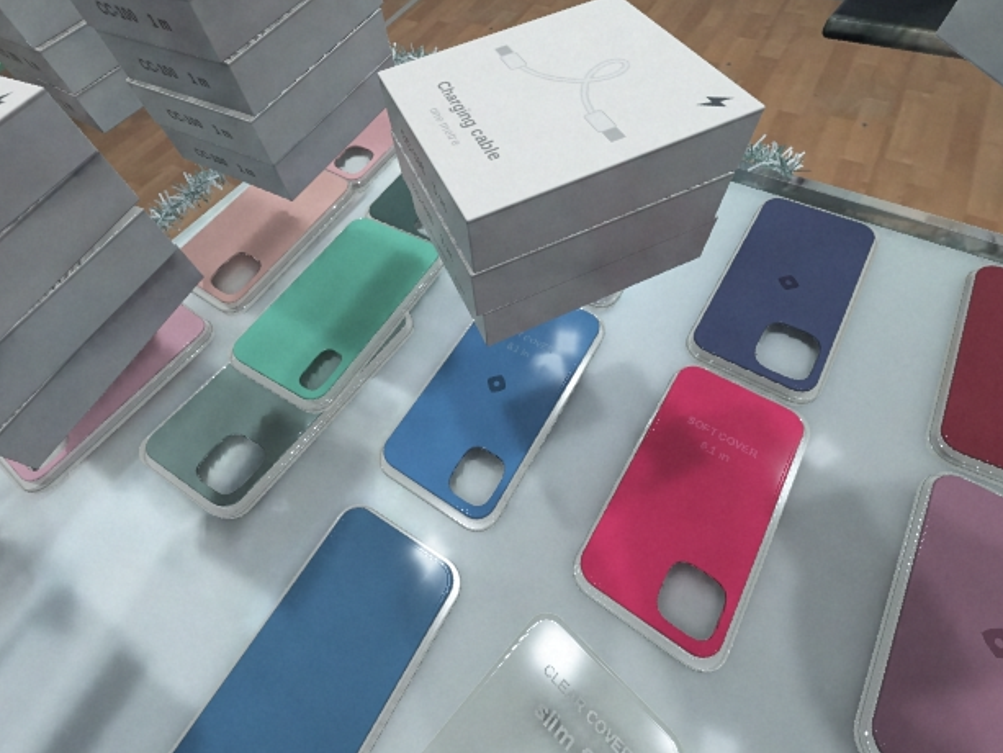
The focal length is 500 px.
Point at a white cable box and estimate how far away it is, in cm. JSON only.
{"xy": [547, 107], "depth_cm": 12.9}
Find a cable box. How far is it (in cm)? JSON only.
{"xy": [84, 295], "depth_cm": 14.7}
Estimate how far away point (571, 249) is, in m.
0.136
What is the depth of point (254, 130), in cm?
17.4
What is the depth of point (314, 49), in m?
0.183
